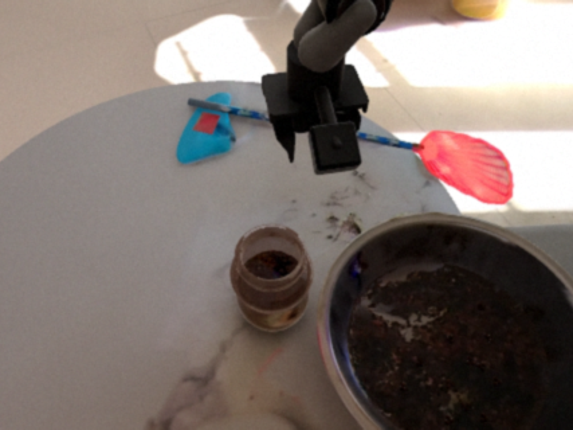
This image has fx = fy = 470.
Q1. From the camera, how far is the pink fly swatter located at 462,152?
A1. About 706 mm

Q2. Tell me if the spot at 357,323 is farther away than the spot at 321,65.
A2. Yes

Q3. Depth reading at the spot at 426,161?
A3. About 669 mm

